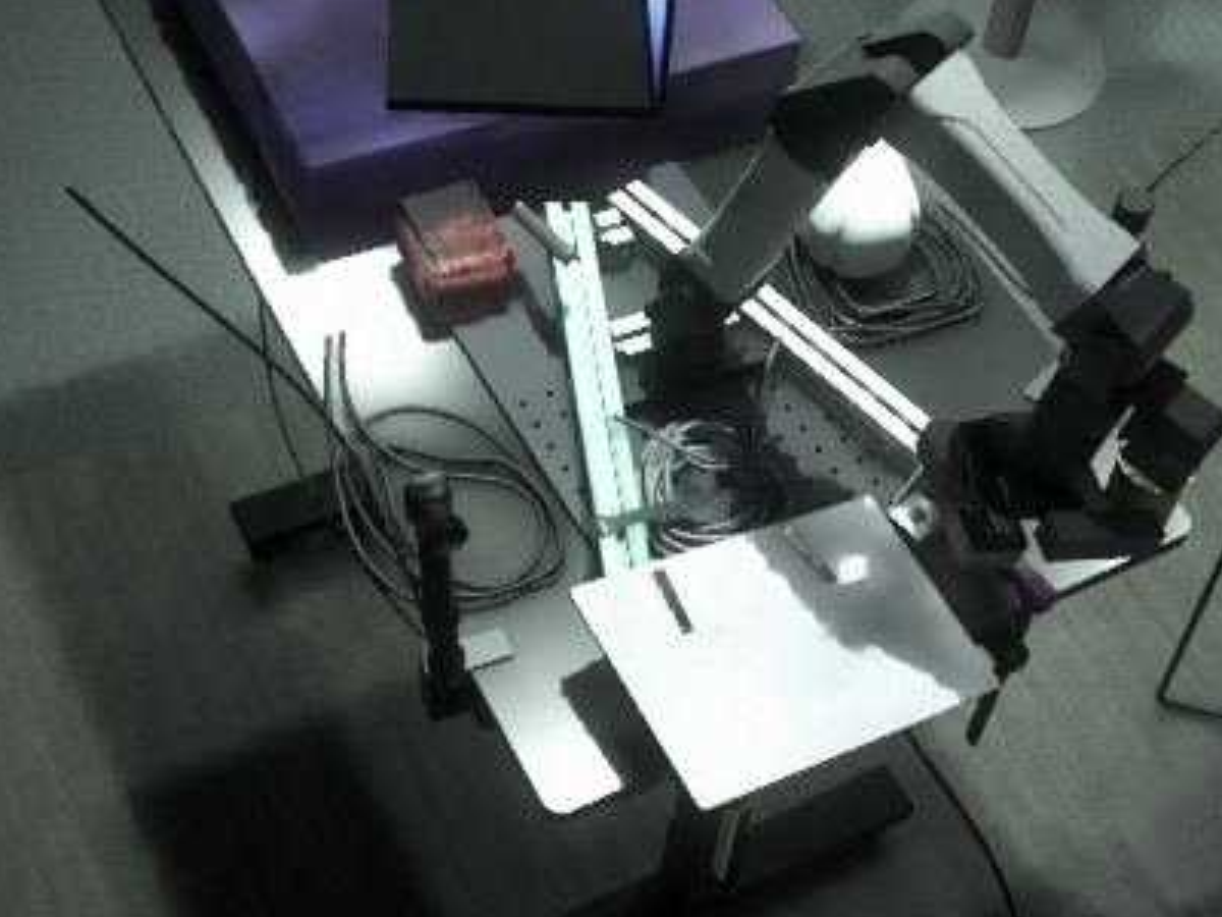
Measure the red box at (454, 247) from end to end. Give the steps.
True span ≈ 10.9 cm
Edges: (437, 189), (473, 311)
Span in pixels = √((473 - 437)² + (311 - 189)²) = 127 px
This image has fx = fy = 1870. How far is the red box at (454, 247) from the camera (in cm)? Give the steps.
Distance from the camera = focal length × true span / span in pixels = 1870 × 10.9 / 127 = 160.5 cm
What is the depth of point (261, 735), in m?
2.350
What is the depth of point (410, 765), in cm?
235.1
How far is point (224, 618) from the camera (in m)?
2.441
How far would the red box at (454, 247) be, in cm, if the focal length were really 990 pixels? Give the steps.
Distance from the camera = focal length × true span / span in pixels = 990 × 10.9 / 127 = 85.0 cm
